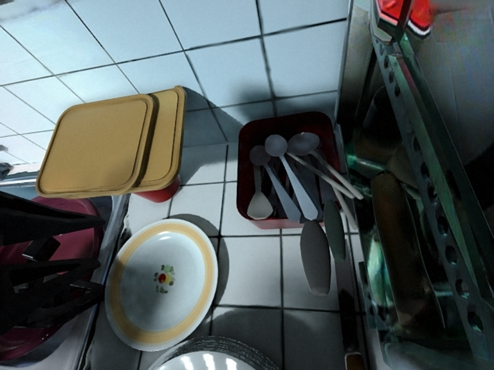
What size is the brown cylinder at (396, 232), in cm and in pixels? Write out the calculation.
Real span ≈ 17.6 cm
Opposite edges: (379, 174), (423, 326)
Span in the image = √((423 − 379)² + (326 − 174)²) = 158 px
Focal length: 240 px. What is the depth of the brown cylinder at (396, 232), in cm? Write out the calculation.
Distance = focal length × real span ÷ span in the image = 240 × 17.6 ÷ 158 = 26.7 cm
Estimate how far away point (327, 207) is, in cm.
31.7
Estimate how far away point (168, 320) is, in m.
0.374
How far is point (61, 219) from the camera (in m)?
0.183
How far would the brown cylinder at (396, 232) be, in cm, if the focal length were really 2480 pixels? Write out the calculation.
Distance = focal length × real span ÷ span in the image = 2480 × 17.6 ÷ 158 = 276.3 cm
